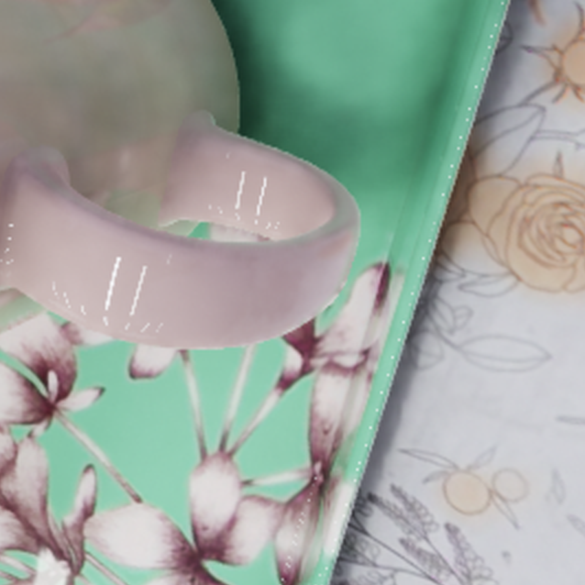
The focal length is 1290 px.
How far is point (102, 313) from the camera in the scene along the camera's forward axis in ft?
0.682

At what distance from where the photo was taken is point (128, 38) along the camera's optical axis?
251mm

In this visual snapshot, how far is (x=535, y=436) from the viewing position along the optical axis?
0.299 meters

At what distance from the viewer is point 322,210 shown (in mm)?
262

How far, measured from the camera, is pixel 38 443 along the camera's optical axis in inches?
13.64

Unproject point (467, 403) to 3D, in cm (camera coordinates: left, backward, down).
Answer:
(-4.1, -30.3, 2.6)

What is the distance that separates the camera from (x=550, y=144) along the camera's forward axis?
280 millimetres

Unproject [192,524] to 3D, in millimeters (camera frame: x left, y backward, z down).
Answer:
(26, -335, 59)

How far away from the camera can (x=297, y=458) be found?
1.045ft

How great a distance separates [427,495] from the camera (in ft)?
1.027

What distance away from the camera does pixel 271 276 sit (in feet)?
0.709
